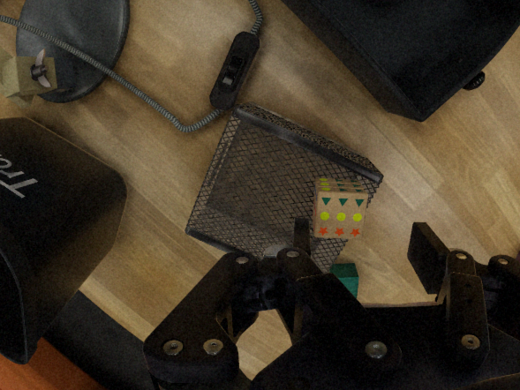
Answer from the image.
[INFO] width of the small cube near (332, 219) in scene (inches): 1.2
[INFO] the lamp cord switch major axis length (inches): 2.5
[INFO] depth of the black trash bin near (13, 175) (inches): 6.6
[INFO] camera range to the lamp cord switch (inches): 8.9
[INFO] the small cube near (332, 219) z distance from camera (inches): 7.3
